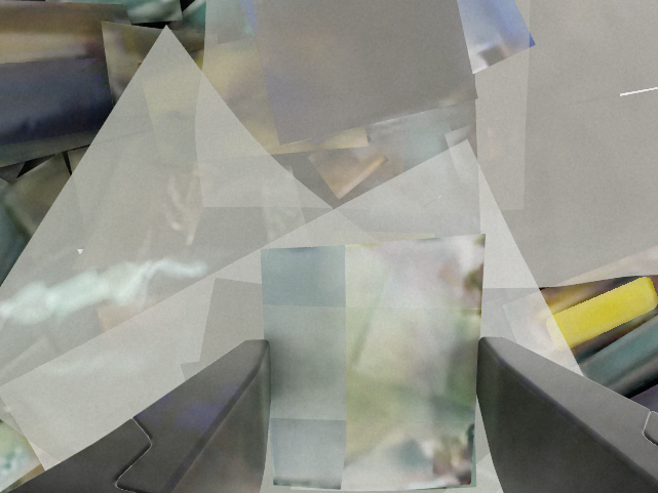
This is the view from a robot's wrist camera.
From the camera, how far is the spot at (219, 405) in cm? Round it. Reply in plain English.
Answer:
Seen from the camera, the spot at (219, 405) lies at a depth of 8 centimeters.
How far away from the viewer does the grey-green flat rectangle @ (385, 369) sit in cm? Round it. Reply in plain English.
Answer:
The grey-green flat rectangle @ (385, 369) has a depth from the camera of 11 centimeters.
Quick one: depth of the spot at (116, 60) in cm? Round it. Reply in plain English.
Answer:
The scene depth at the spot at (116, 60) is 14 centimeters.
How far does the spot at (62, 13) lie from the point of view of this shot in cm? Round it. Reply in plain English.
Answer:
The spot at (62, 13) is at a depth of 13 centimeters.
Answer this for the image: the spot at (301, 461) closer to the camera than the spot at (43, 71)?
Answer:
Yes.
